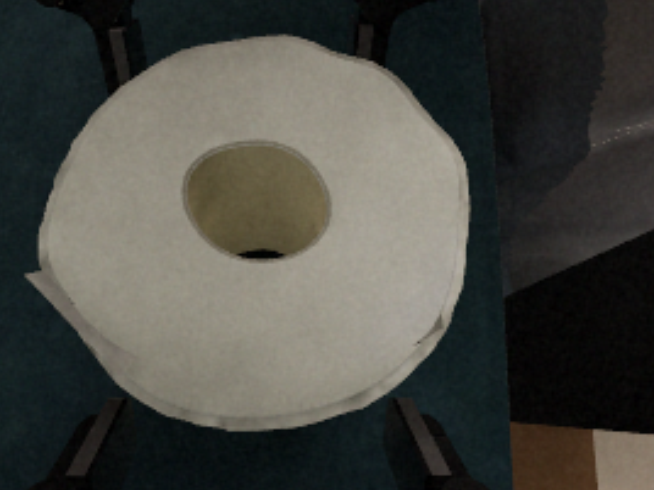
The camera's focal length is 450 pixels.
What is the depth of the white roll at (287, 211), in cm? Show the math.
Physical size: about 12.5 cm
Endpoints: (104, 367), (417, 102)
Size in the image = sqrt((417 - 104)^2 + (367 - 102)^2) = 410 px
Depth = focal length * physical size / size in the image = 450 * 12.5 / 410 = 13.7 cm
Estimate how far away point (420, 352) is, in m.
0.128
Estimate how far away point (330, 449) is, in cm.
21.1
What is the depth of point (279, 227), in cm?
20.2
